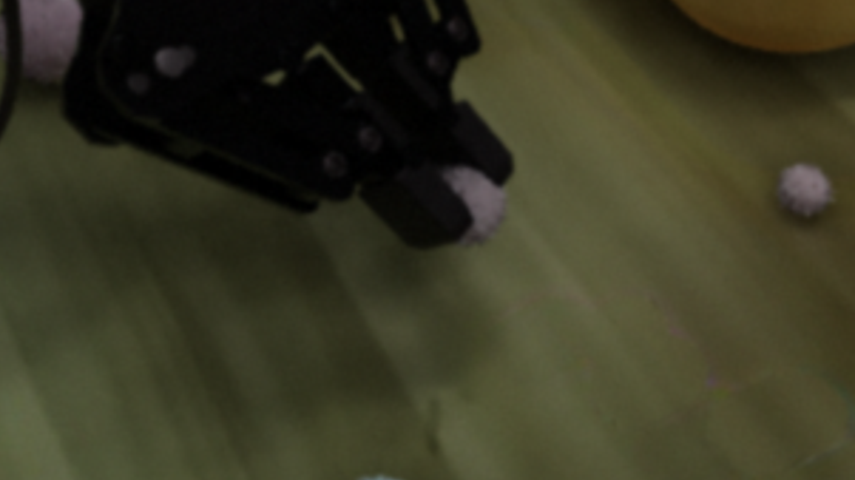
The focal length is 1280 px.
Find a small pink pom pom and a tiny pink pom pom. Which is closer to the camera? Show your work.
Small pink pom pom: at (484, 197), depth ≈ 27.3 cm
Tiny pink pom pom: at (808, 186), depth ≈ 32.9 cm
Compare the depths: 27.3 < 32.9
Closer: small pink pom pom
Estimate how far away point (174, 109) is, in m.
0.229
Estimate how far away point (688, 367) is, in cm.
30.8
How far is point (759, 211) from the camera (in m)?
0.337
